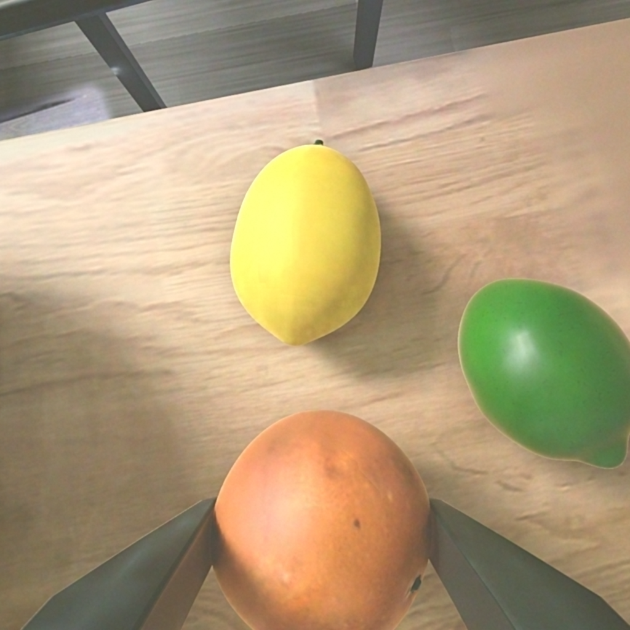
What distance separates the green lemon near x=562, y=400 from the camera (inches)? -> Around 6.4 in.
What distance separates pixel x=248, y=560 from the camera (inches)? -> Around 5.1 in.
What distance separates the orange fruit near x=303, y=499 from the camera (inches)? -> Around 5.1 in.
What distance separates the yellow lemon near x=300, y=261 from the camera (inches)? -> Around 6.7 in.
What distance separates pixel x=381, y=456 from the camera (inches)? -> Around 5.7 in.
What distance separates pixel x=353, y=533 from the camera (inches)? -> Around 4.9 in.
